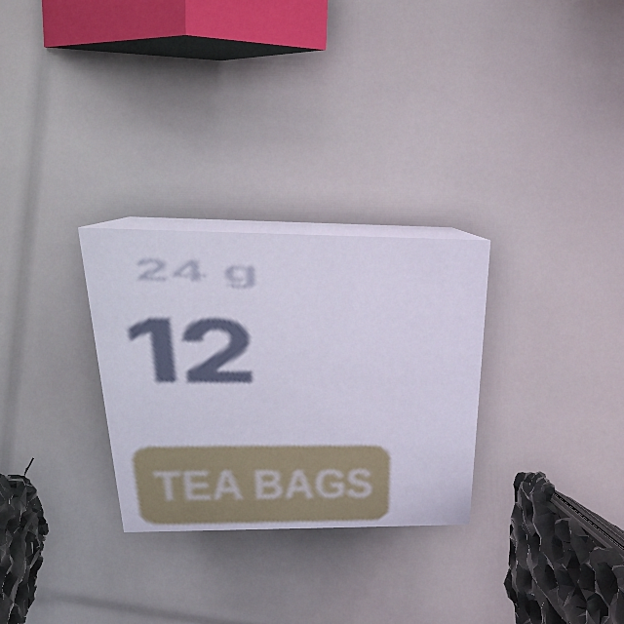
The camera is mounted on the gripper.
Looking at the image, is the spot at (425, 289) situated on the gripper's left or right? right
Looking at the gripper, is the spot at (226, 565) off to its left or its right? left
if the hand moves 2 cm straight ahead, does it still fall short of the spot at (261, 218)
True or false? true
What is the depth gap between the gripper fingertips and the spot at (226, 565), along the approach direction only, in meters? 0.017
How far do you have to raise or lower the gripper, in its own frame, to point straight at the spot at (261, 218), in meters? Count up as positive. 0.036
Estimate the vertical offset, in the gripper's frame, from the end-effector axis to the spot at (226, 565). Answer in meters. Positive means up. -0.031
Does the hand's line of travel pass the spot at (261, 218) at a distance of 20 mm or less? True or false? false
